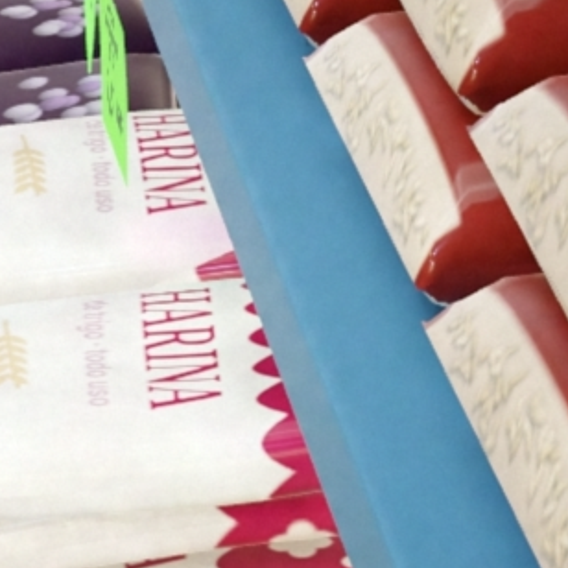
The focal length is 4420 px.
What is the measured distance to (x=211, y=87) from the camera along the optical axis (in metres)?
1.048

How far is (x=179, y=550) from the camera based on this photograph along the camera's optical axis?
145.2cm

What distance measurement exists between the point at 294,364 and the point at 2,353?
1.817ft

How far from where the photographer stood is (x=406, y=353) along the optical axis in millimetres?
903

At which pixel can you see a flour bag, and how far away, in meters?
[209,417], 1.441 meters

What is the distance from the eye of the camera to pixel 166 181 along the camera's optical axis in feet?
5.357

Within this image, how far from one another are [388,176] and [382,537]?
0.363 feet

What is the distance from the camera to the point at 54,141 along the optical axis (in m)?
1.663

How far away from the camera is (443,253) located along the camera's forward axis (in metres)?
0.884

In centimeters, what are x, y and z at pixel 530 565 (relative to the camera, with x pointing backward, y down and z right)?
(-81.5, 5.2, 4.5)

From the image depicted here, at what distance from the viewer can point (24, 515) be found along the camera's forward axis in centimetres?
143.5

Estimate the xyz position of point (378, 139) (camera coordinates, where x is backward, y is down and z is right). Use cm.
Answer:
(-92.9, -3.0, 2.0)

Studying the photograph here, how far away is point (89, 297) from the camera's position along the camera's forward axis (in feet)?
4.990
